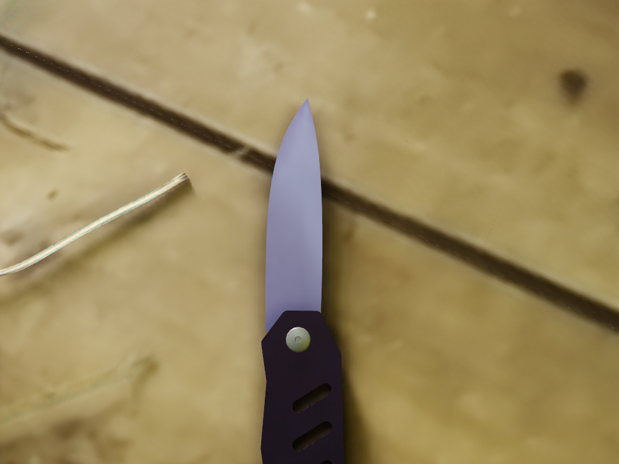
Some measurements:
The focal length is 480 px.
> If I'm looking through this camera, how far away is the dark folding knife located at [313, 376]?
about 10.0 cm
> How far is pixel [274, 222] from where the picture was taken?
about 10.8 cm
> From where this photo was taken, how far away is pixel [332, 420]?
about 9.8 cm
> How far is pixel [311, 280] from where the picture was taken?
about 10.5 cm
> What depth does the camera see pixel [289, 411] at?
about 9.8 cm
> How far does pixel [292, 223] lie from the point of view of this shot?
about 10.8 cm
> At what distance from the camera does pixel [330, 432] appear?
about 9.8 cm
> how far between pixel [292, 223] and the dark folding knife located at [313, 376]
about 3.3 cm
